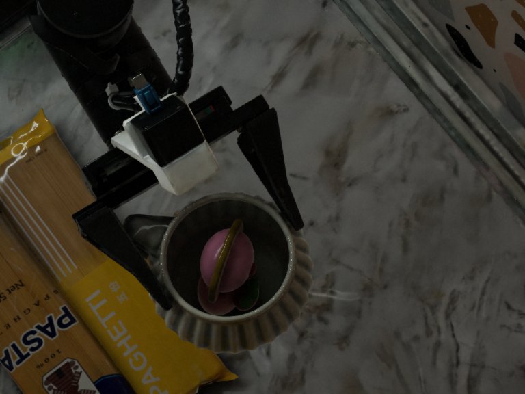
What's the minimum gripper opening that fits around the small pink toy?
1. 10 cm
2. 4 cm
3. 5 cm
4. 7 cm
2

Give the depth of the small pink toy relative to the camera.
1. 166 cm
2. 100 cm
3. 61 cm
2

